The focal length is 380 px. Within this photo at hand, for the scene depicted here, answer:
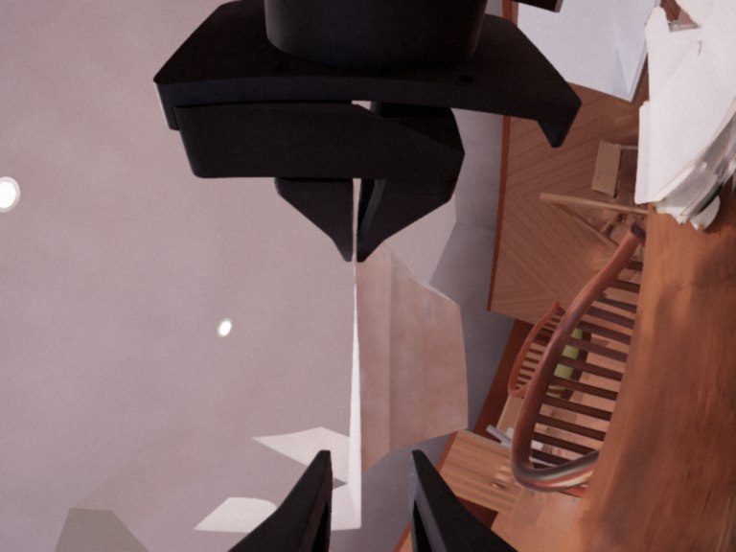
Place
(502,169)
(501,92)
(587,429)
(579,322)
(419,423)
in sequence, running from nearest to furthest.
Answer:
(501,92)
(419,423)
(587,429)
(579,322)
(502,169)

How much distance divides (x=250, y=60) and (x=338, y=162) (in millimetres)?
33

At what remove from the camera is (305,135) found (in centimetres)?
8.4

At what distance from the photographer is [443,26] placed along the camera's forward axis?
0.067 m

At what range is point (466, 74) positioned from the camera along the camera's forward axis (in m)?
0.076

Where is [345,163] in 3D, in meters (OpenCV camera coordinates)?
(-0.005, -0.027, 0.090)

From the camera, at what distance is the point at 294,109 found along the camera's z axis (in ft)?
0.254

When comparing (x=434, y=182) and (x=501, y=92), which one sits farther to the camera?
(x=434, y=182)

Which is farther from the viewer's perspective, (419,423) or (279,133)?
(419,423)

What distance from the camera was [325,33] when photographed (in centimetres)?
6.7

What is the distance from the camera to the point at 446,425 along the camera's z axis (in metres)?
0.390

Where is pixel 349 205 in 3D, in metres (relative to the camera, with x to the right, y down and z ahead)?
(-0.005, -0.020, 0.105)

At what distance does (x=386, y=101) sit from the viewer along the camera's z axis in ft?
0.248

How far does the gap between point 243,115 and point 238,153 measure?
0.037ft

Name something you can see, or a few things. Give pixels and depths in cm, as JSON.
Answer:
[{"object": "chair", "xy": [539, 480], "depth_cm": 61.0}]

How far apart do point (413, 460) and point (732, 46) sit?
1.084 feet

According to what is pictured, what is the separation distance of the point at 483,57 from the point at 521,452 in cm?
94.1

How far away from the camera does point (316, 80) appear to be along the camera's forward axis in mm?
71
